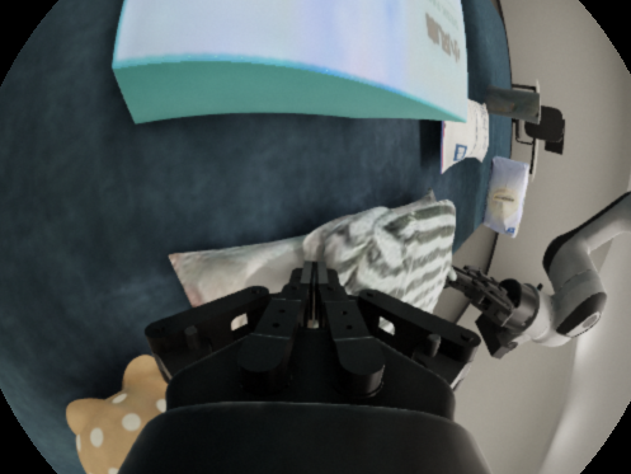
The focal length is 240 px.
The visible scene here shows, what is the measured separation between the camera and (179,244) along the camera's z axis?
13.1 cm

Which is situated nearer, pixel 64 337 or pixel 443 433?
pixel 443 433

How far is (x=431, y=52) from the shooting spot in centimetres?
7.6

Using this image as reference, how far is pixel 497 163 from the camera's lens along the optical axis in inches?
18.79

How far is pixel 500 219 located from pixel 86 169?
732 mm

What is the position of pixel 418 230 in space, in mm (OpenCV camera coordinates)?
(81, -5, 180)

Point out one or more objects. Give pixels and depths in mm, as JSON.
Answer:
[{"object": "white packet", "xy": [466, 141], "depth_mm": 243}]

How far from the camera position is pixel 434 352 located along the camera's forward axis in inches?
2.86

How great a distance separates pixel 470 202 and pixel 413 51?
469 mm

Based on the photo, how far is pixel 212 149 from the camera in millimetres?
126

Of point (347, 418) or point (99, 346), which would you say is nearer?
point (347, 418)

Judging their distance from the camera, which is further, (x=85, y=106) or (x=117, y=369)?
(x=117, y=369)

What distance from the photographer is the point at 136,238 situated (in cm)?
11.3

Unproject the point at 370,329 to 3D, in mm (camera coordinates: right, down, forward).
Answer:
(25, 43, 105)

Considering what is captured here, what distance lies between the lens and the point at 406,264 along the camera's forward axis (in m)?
0.18

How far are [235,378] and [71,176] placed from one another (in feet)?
0.42

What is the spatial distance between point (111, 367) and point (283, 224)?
0.571 ft

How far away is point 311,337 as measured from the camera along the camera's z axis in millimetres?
78
